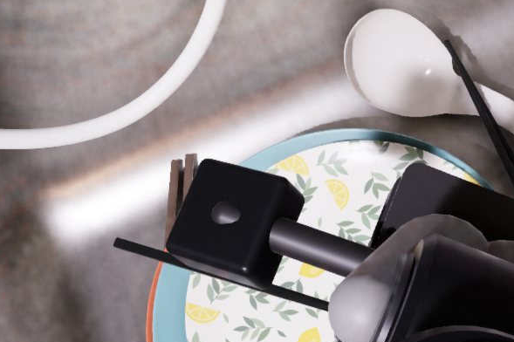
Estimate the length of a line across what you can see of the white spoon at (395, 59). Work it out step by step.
Actual size ≈ 7.4 cm
Endpoints: (372, 11), (423, 115)
Apparent size = sqrt((423 - 372)^2 + (115 - 11)^2) = 116 px
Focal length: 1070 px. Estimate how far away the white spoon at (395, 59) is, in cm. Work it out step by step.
Distance from the camera = focal length * actual size / apparent size = 1070 * 7.4 / 116 = 68.3 cm
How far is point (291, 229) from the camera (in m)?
0.405
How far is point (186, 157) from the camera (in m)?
0.687
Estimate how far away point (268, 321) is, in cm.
62.5
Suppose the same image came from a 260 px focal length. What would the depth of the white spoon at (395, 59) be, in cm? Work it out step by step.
Distance from the camera = focal length * actual size / apparent size = 260 * 7.4 / 116 = 16.6 cm
